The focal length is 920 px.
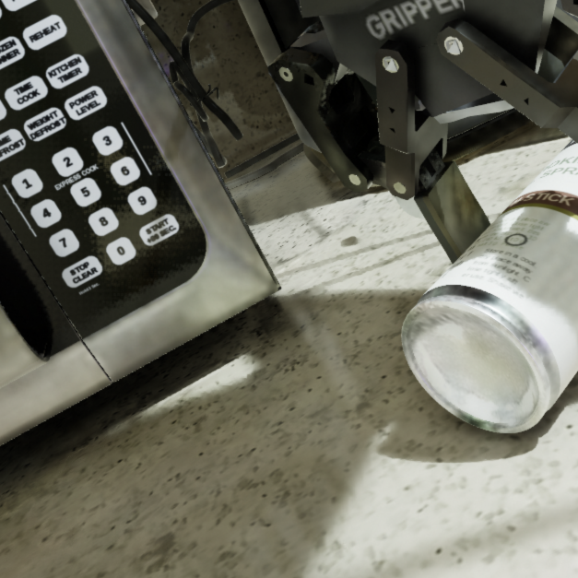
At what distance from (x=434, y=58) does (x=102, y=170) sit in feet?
0.56

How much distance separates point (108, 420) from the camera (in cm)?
45.3

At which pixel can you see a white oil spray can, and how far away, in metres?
(511, 326), 0.263 metres

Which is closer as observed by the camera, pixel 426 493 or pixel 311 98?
pixel 426 493

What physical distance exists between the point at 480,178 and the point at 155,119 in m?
0.20

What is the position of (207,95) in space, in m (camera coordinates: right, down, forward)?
(-0.063, -0.152, 0.714)

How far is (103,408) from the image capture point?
18.46 inches

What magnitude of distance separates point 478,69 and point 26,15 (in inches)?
7.79

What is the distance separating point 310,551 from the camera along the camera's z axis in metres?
0.29

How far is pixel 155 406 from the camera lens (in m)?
0.44

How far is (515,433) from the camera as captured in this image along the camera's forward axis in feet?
0.95

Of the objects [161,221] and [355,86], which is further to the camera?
[161,221]

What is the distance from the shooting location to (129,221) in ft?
1.31

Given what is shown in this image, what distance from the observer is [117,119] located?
38.7 centimetres

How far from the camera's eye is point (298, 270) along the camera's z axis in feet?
1.68

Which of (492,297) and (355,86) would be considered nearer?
(492,297)

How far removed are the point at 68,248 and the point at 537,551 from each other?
24.1 centimetres

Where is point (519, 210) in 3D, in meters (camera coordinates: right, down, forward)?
(0.077, -0.026, 0.303)
